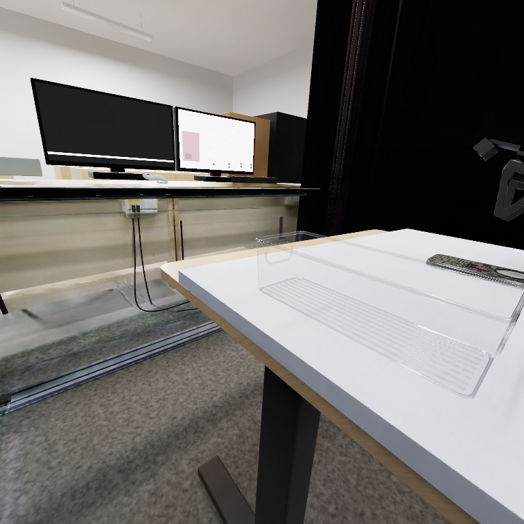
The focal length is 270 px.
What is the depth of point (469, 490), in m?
0.15
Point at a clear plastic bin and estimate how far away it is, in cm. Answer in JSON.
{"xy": [326, 278], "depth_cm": 27.5}
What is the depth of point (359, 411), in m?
0.20
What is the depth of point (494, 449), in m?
0.17
